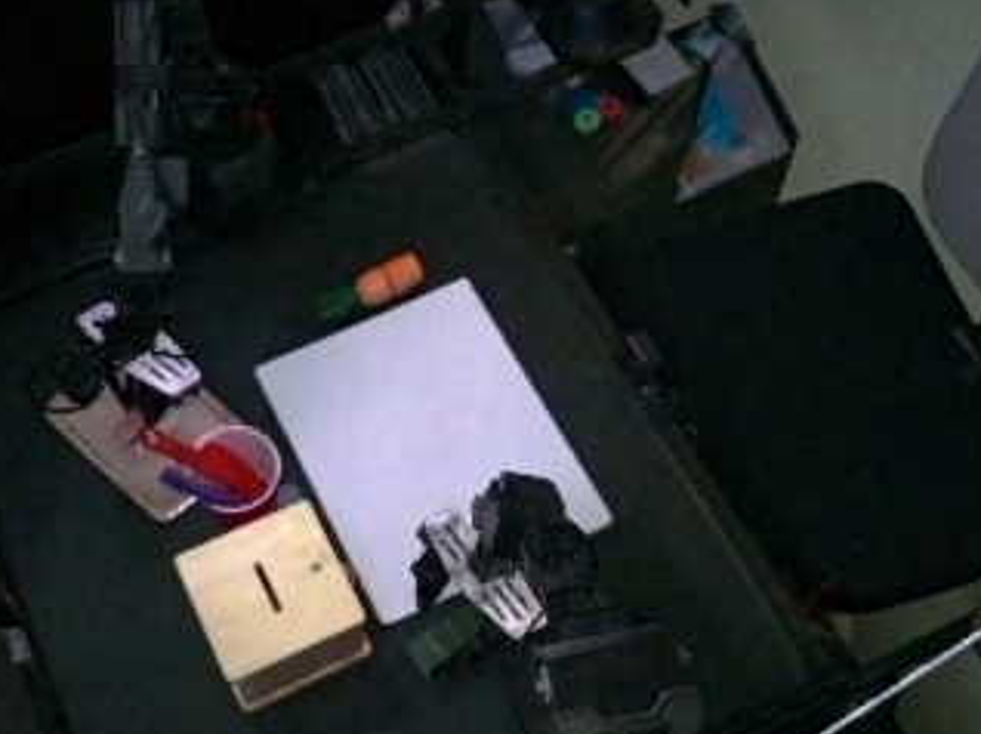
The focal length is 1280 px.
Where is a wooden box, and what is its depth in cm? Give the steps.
Location: (251, 624)
Endpoints: (243, 524), (314, 683)
Apparent size = √((314 − 243)² + (683 − 524)²) = 174 px
Real size ≈ 18.2 cm
Distance from the camera = focal length × real size / apparent size = 1280 × 18.2 / 174 = 133.9 cm
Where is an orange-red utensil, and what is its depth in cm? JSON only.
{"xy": [223, 461], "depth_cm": 136.1}
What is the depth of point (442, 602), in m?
1.369
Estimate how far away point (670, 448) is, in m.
1.428
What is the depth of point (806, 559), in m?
1.601
